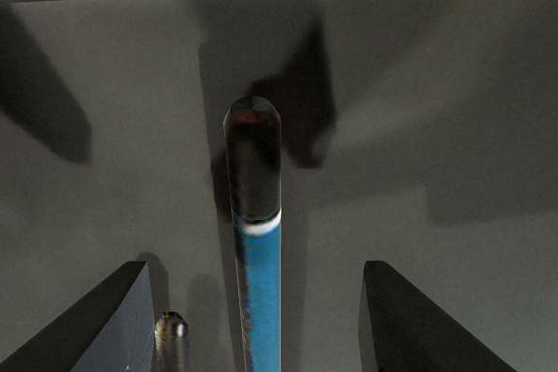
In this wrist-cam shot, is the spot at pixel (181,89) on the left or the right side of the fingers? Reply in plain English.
To center on the spot at pixel (181,89), the arm must translate left.
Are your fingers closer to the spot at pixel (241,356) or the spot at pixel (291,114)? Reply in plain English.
Of the spot at pixel (241,356) and the spot at pixel (291,114), the one the claw is nearest to is the spot at pixel (291,114).
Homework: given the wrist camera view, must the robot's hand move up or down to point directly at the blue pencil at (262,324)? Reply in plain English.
In the camera picture, the vertical way to aim at the blue pencil at (262,324) is down.
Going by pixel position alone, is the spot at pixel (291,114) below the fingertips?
No.
